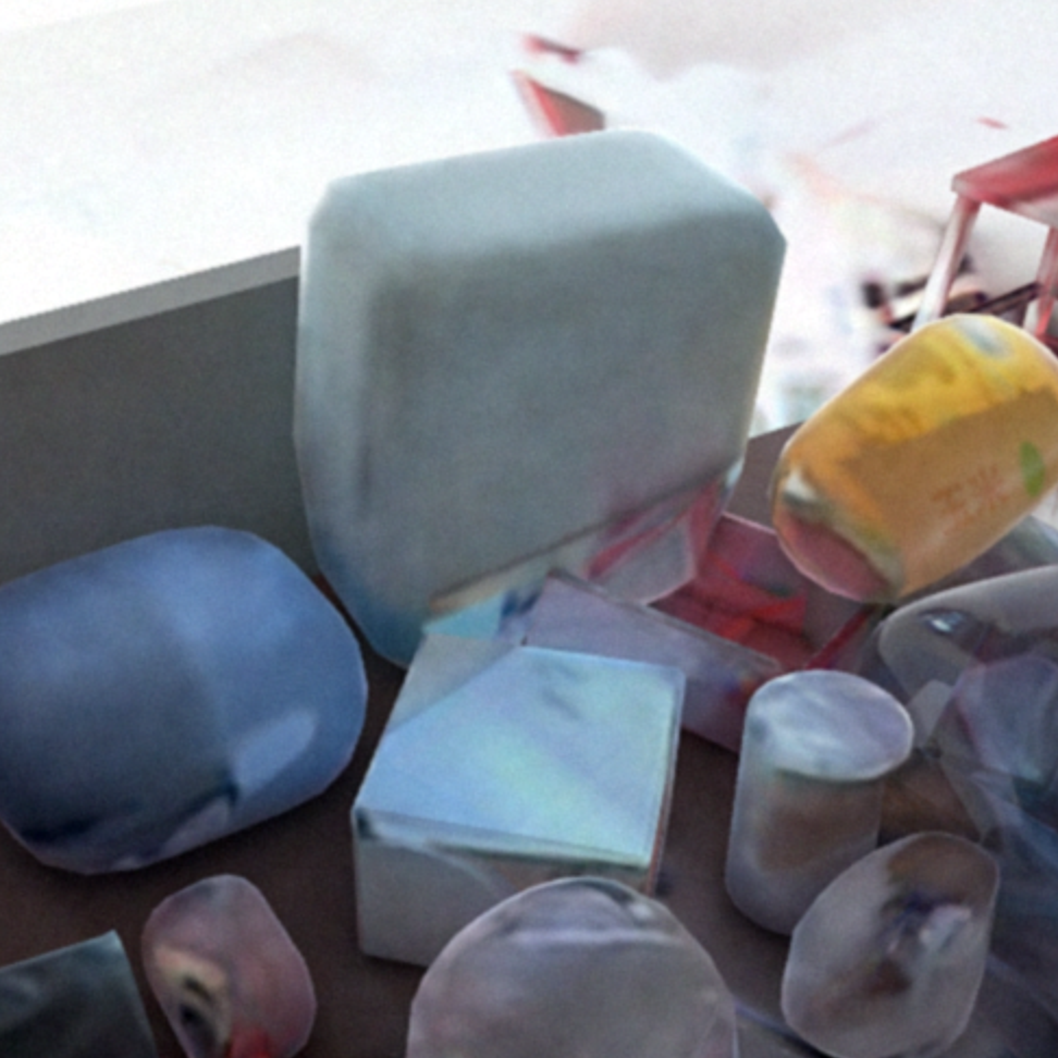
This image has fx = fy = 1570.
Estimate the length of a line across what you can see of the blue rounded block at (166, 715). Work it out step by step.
True size ~ 13.7 cm
Edge pixels: (104, 549), (213, 840)
Size in pixels = sqrt((213 - 104)**2 + (840 - 549)**2) = 311 px
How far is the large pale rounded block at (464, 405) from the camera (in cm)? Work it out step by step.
True size ~ 20.8 cm
Edge pixels: (294, 435), (763, 355)
Size in pixels = sqrt((763 - 294)**2 + (435 - 355)**2) = 476 px
Distance from the camera = focal length * true size / size in pixels = 1570 * 20.8 / 476 = 68.6 cm
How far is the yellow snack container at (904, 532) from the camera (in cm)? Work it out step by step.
True size ~ 14.9 cm
Edge pixels: (799, 568), (1052, 352)
Size in pixels = sqrt((1052 - 799)**2 + (568 - 352)**2) = 333 px
Distance from the camera = focal length * true size / size in pixels = 1570 * 14.9 / 333 = 70.2 cm
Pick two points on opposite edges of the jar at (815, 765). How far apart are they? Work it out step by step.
True size ~ 10.3 cm
Edge pixels: (760, 924), (847, 675)
Size in pixels = sqrt((847 - 760)**2 + (924 - 675)**2) = 264 px
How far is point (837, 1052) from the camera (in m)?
0.537
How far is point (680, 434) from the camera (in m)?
0.686
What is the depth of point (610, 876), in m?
0.543
